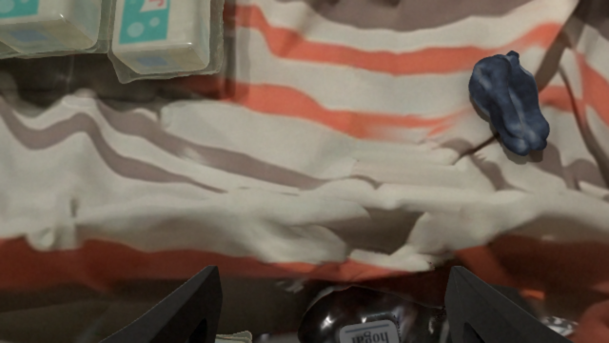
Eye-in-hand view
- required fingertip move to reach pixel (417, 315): right: 0.076 m, down: 0.164 m, forward: 0.134 m
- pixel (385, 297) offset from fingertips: right: 0.051 m, down: 0.156 m, forward: 0.143 m
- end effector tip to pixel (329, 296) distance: 0.208 m
